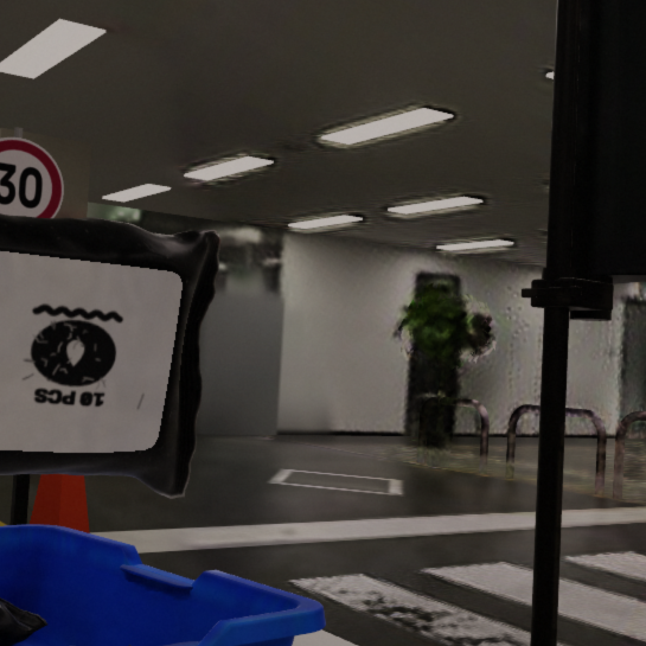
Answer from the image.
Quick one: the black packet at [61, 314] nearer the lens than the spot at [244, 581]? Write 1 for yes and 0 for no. 1
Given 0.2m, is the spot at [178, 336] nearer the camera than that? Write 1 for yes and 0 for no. 0
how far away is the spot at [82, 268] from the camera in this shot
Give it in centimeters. 28.9cm.
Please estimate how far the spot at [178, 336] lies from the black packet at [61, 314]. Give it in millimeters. 39mm.
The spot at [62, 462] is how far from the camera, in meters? 0.295m.
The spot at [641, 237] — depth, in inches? 79.5in.
